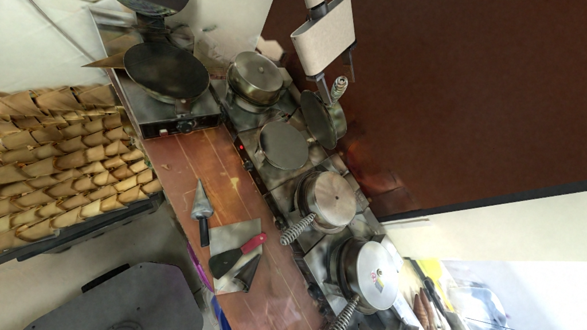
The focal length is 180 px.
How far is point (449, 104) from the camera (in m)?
0.475
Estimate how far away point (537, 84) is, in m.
0.369
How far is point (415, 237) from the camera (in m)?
0.672
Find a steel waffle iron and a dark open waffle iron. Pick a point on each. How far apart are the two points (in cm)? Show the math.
Steel waffle iron: pixel (368, 268), depth ≈ 51.4 cm
Dark open waffle iron: pixel (154, 61), depth ≈ 51.5 cm
Offset in the image plane ≈ 87.5 cm
Depth offset = 51.5 − 51.4 = 0.1 cm
Distance = √(offset in the image plane² + depth offset²) = √(87.5² + 0.1²) = 87.5 cm
